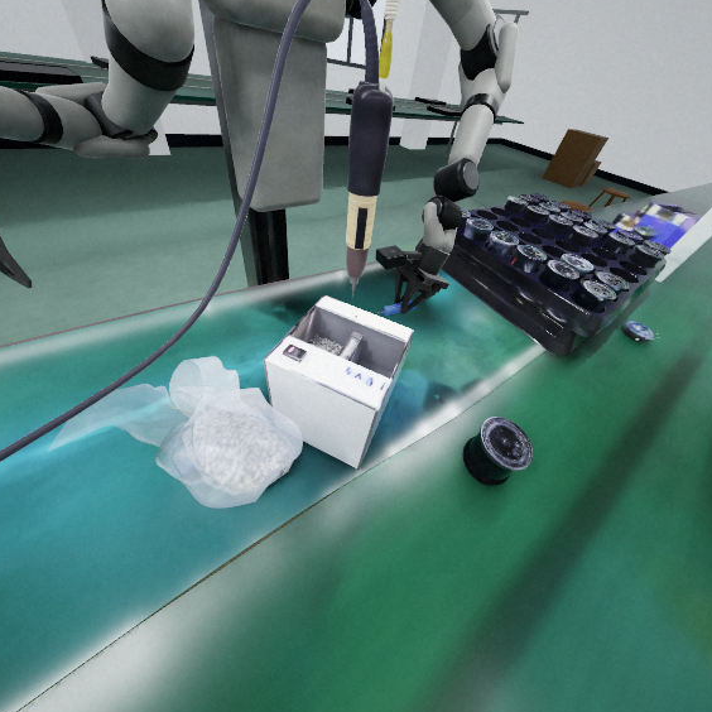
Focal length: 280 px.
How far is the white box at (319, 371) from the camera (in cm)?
31.5
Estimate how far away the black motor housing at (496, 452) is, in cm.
40.2
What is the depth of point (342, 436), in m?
0.349
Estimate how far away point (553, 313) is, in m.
0.628
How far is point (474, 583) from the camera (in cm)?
32.8
